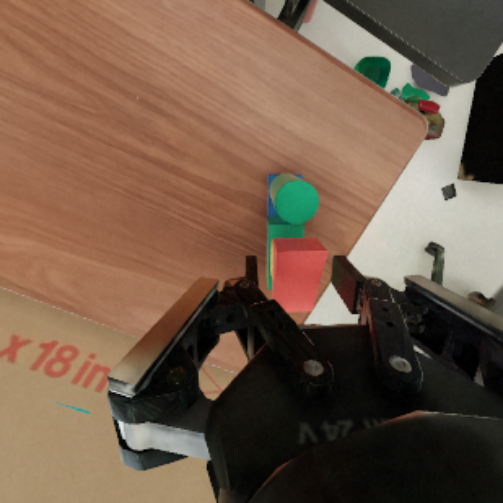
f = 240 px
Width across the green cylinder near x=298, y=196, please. about 2.8 cm
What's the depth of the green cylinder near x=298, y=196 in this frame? about 15.8 cm
